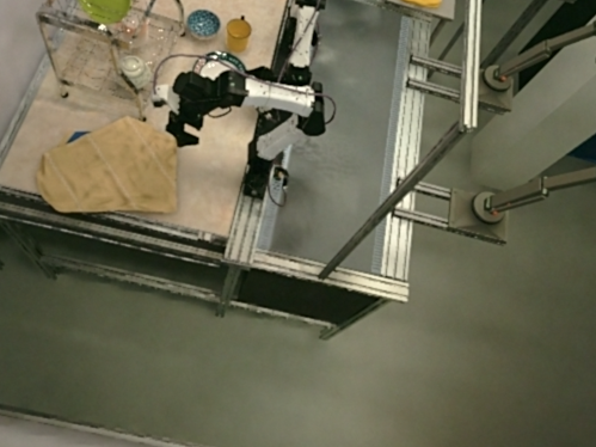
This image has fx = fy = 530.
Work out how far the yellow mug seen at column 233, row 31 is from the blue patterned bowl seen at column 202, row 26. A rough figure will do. Straight line: 0.1 meters.
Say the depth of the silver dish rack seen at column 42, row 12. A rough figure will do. 1.3 meters or so.
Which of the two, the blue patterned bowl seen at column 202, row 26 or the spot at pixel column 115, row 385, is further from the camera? The spot at pixel column 115, row 385.
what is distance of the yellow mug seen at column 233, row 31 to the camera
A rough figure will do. It's roughly 1.9 meters from the lens.
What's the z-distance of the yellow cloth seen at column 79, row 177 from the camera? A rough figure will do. Around 1.6 meters.
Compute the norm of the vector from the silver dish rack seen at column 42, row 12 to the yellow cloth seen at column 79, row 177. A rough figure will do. Straight line: 0.5 meters.
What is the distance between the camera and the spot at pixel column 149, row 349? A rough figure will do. The depth is 2.4 meters.
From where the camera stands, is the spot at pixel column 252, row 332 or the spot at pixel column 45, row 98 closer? I'd say the spot at pixel column 45, row 98.
